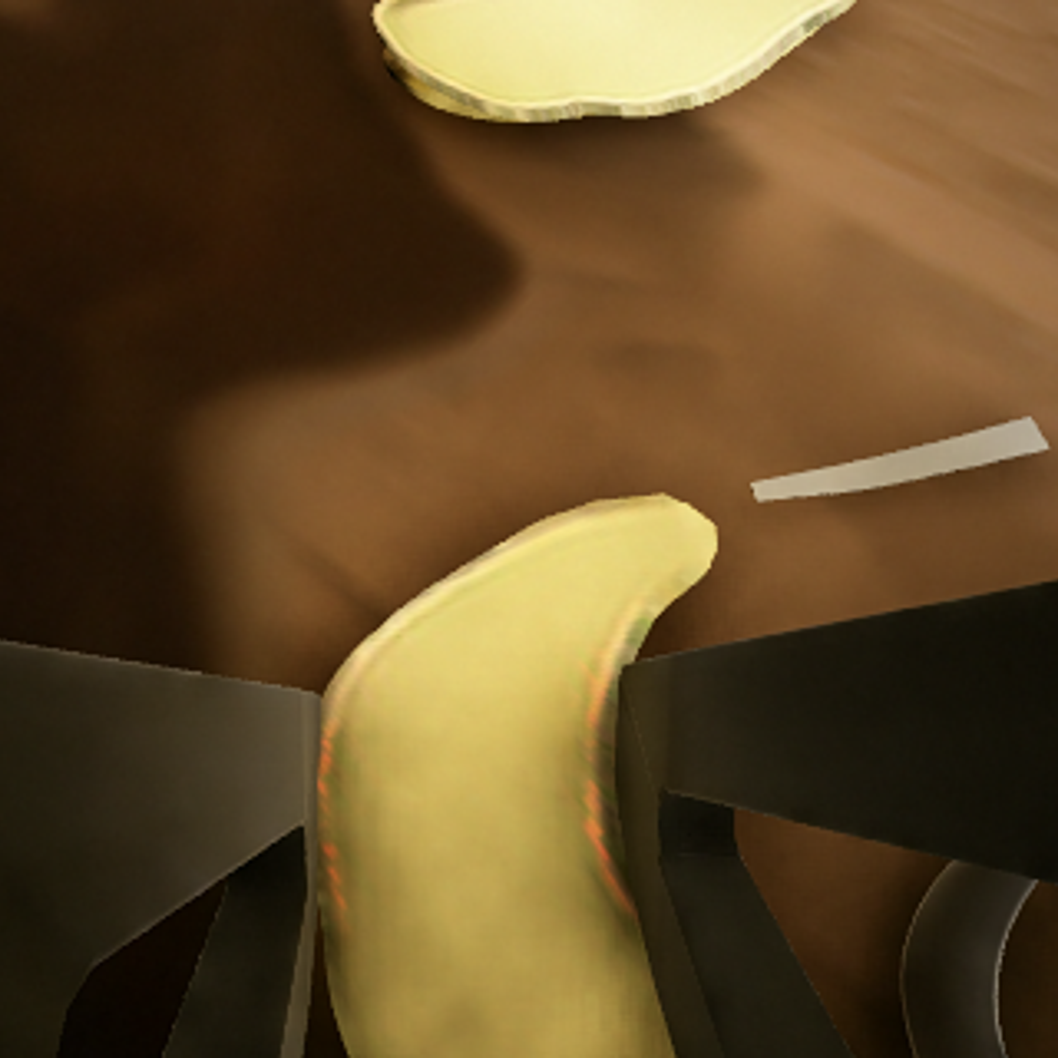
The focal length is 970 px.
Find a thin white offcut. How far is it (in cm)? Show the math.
Position in the image: (848, 477)
Edges: (757, 500), (1039, 433)
Span in pixels = √((1039 - 757)² + (500 - 433)²) = 290 px
True span ≈ 3.6 cm
Distance = focal length × true span / span in pixels = 970 × 3.6 / 290 = 12.0 cm
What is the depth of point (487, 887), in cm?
8.2
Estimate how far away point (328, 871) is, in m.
0.08
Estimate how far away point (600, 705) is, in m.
0.09
